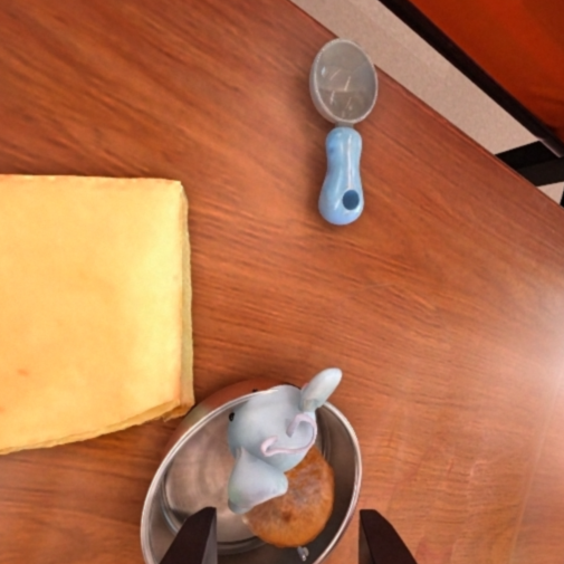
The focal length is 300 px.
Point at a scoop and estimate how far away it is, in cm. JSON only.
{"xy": [343, 104], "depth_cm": 16.1}
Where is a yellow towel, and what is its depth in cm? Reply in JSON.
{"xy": [2, 324], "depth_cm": 11.2}
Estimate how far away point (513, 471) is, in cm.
24.0
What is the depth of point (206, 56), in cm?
13.7
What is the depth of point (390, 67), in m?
0.916
